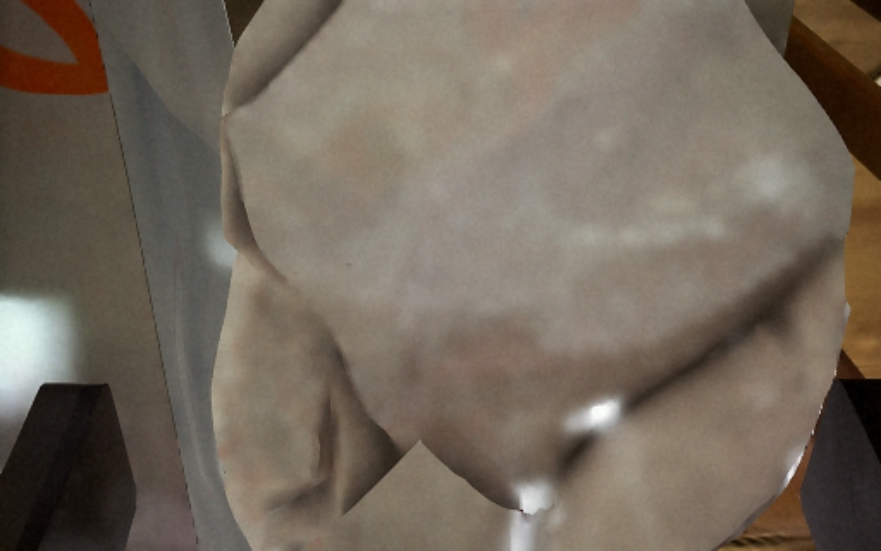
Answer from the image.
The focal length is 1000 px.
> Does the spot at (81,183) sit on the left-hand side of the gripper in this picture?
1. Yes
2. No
1. Yes
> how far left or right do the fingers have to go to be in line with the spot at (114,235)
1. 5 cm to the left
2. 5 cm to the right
1. 5 cm to the left
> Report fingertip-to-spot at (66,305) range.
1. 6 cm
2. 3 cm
1. 6 cm
